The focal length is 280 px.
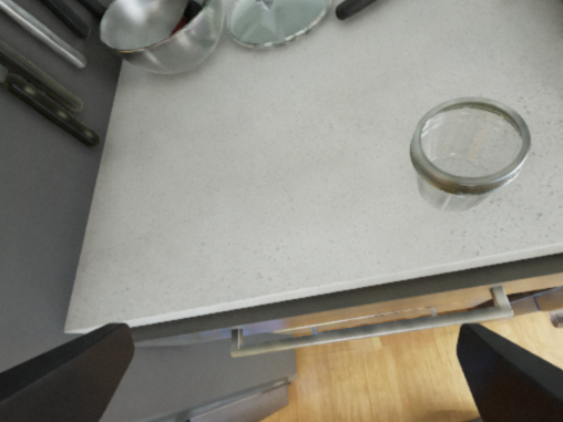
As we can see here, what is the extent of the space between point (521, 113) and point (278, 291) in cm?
32.0

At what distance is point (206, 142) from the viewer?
1.379ft

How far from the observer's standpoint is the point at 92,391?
0.07 m

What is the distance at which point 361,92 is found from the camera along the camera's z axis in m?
0.36

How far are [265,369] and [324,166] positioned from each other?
0.72m

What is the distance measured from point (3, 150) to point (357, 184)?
1.276 feet

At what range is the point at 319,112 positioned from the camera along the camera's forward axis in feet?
1.23

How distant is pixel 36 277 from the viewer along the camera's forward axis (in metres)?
0.35

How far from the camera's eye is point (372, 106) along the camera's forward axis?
34.9 centimetres

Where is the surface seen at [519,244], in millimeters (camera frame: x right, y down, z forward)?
(219, 31, 227)

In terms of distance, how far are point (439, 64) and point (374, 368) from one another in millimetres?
999

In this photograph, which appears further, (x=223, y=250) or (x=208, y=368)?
(x=208, y=368)

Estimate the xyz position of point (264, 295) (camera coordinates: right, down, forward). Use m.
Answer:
(-0.012, 0.089, 0.294)

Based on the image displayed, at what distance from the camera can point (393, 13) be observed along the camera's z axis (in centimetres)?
40.5

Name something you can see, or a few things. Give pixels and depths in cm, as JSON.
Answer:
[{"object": "counter drawer", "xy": [372, 300], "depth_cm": 29.4}, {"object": "steel bowl", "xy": [142, 39], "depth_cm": 54.6}, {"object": "glass pot lid", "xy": [266, 23], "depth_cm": 45.7}]

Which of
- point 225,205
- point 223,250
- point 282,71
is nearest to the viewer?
point 223,250

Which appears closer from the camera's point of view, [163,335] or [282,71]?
[163,335]

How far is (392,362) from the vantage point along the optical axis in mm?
952
